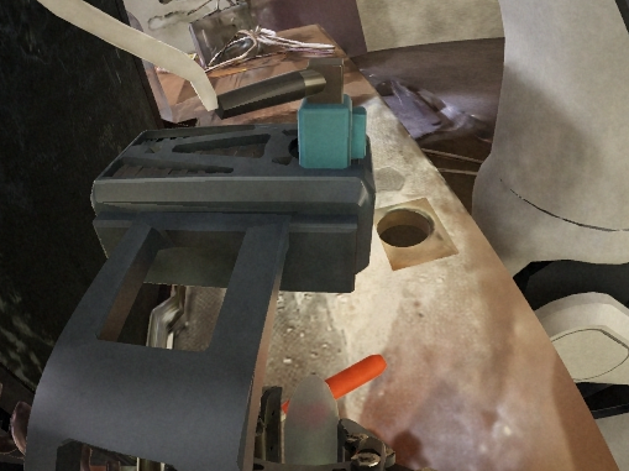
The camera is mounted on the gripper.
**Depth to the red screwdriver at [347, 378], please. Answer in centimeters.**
23 cm.

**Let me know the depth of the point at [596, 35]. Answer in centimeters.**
19 cm.

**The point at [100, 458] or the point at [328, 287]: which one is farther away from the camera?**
The point at [100, 458].

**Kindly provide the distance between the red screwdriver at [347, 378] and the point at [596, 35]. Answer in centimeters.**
29 cm.

